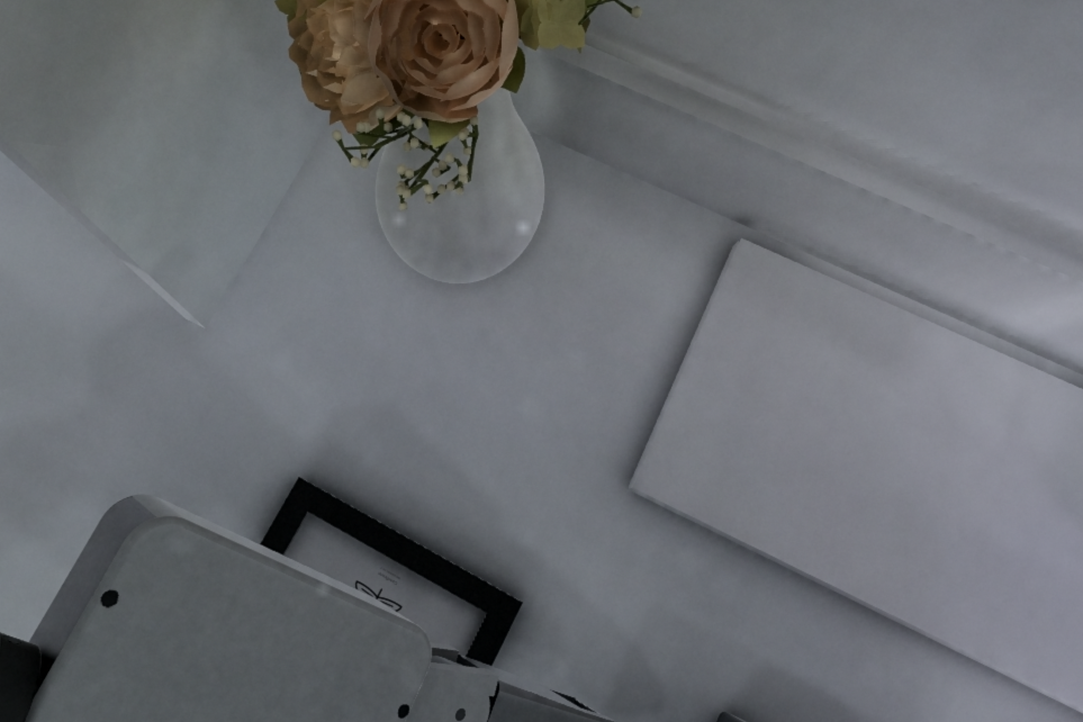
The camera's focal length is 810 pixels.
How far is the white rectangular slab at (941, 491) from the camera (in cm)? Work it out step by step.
True span ~ 18.2 cm
Opposite edges: (882, 614), (1007, 355)
Span in pixels = sqrt((1007 - 882)**2 + (614 - 355)**2) = 288 px
Distance from the camera = focal length * true span / span in pixels = 810 * 18.2 / 288 = 51.2 cm
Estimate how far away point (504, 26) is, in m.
0.270
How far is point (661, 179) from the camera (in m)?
0.539
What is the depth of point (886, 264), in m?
0.507
